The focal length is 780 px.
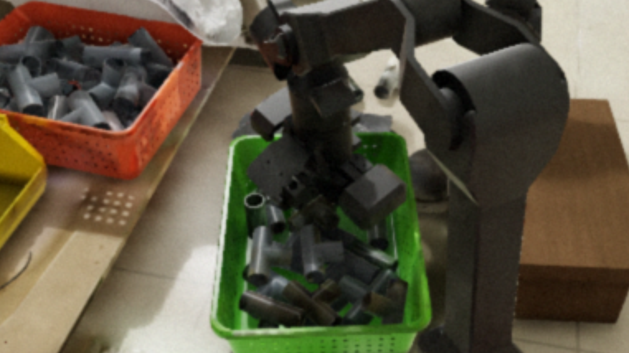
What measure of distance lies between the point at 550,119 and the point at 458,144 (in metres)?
0.06

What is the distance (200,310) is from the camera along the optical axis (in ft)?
2.70

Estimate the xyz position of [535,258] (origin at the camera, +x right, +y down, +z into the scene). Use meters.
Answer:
(0.204, 0.076, 0.709)

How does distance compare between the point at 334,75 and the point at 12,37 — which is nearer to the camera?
the point at 334,75

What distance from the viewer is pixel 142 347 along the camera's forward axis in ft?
2.61

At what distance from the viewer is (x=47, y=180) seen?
0.88 metres

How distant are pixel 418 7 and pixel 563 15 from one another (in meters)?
0.84

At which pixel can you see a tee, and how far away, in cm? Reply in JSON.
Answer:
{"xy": [312, 304], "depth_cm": 77.0}

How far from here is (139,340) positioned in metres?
0.80

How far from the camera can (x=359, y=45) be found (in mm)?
555

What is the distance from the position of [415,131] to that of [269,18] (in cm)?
34.4

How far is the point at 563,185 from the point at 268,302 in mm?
320

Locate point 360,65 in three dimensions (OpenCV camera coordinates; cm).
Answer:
(6.8, -16.4, 113.5)

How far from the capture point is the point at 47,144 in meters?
0.86

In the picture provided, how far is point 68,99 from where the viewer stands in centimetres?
88.4

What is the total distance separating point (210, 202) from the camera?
93.9cm

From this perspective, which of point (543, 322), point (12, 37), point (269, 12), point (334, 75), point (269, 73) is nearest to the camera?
point (334, 75)

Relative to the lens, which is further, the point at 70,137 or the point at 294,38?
the point at 70,137
